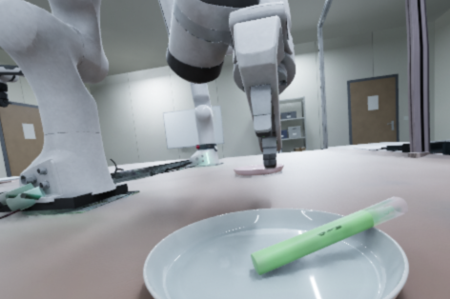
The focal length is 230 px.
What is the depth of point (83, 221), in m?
0.386
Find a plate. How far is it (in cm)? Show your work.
Position in the image: (245, 171)
Edge pixels: (234, 170), (281, 169)
Span in pixels = sqrt((281 - 234)^2 + (170 - 169)^2) = 47 px
Real span: about 16.2 cm
Depth = focal length * real span / span in pixels = 230 * 16.2 / 47 = 79.3 cm
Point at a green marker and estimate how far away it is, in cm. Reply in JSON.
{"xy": [337, 229], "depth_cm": 17.7}
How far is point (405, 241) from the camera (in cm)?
21.0
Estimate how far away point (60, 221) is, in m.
0.400
